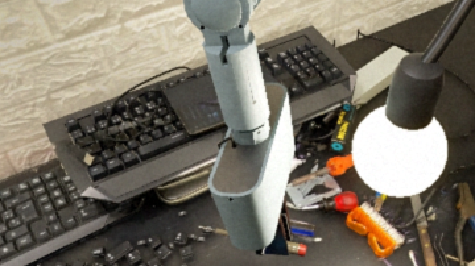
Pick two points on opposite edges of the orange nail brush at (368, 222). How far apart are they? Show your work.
Real size ≈ 8.3 cm
Edge pixels: (354, 209), (394, 248)
Size in pixels = √((394 − 354)² + (248 − 209)²) = 56 px
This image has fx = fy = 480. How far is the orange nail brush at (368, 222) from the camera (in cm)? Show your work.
Distance = focal length × real size / size in pixels = 480 × 8.3 / 56 = 71.1 cm
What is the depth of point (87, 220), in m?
0.696
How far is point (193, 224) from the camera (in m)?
0.715
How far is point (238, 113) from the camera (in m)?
0.416
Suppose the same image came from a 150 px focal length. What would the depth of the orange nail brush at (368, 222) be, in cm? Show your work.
Distance = focal length × real size / size in pixels = 150 × 8.3 / 56 = 22.2 cm
